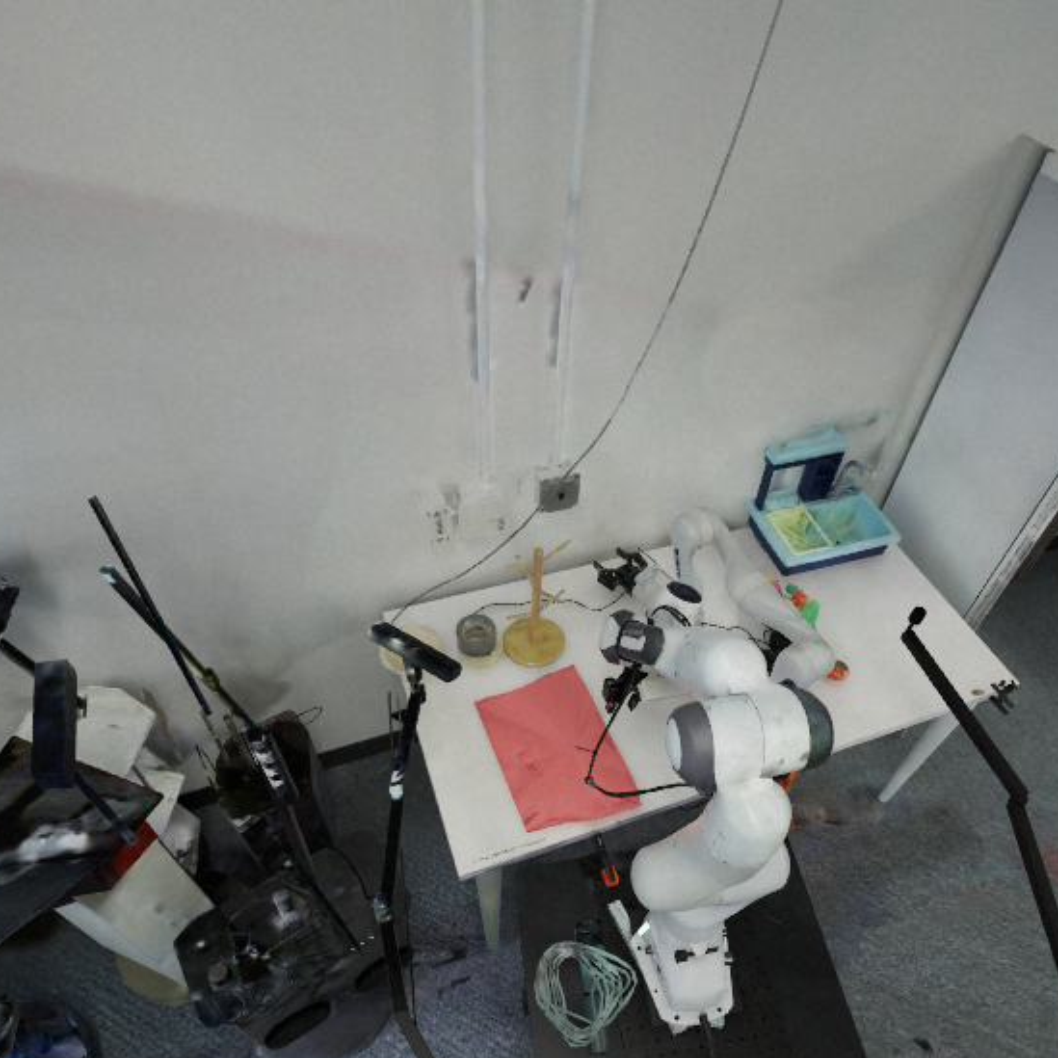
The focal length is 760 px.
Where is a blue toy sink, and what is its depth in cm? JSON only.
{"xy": [843, 525], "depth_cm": 240.2}
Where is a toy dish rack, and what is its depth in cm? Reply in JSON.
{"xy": [793, 517], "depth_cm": 229.9}
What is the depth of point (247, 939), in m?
1.795
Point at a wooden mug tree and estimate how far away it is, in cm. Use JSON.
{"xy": [532, 646], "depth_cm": 199.0}
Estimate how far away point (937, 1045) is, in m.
2.143
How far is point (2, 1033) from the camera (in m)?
1.575
